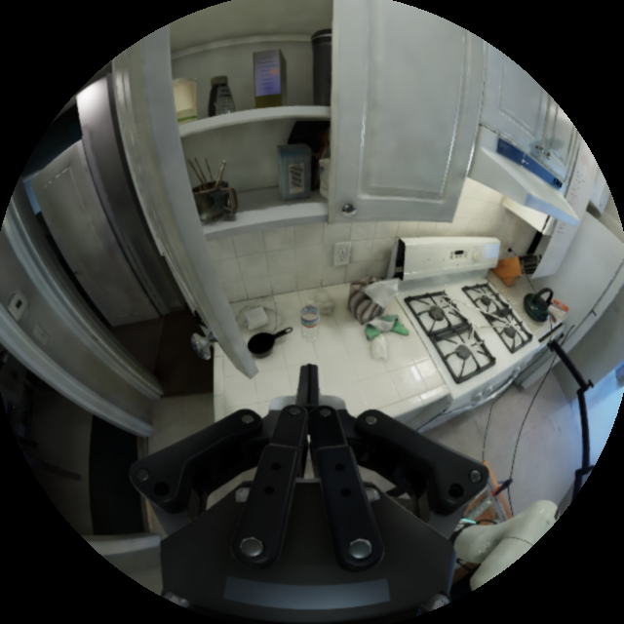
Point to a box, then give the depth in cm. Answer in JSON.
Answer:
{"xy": [269, 70], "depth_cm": 24.8}

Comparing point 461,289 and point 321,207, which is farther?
point 461,289

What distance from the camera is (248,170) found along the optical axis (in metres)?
0.553

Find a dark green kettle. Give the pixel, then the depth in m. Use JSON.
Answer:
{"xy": [530, 306], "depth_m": 0.825}

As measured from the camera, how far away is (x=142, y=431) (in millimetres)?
1158

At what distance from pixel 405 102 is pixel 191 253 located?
0.465m

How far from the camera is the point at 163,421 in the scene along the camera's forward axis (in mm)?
1350

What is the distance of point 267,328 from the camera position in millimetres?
843

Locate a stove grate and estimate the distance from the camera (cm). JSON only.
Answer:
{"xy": [492, 359], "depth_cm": 69.1}

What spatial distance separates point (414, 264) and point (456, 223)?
0.375m

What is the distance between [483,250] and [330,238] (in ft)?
2.769

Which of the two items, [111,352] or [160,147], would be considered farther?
[111,352]

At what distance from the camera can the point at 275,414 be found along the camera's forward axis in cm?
8.9

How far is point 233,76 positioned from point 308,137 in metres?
0.295

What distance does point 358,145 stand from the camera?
32.7cm

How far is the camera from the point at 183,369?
66.44 inches

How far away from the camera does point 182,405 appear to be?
4.812ft

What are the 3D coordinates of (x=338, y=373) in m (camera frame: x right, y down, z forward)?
(0.089, 0.205, 0.713)

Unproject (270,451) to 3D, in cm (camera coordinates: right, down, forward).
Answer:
(-1.3, 4.5, 6.0)

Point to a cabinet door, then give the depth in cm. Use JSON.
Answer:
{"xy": [149, 149], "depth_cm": 6.0}

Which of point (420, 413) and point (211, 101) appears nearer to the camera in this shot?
point (211, 101)
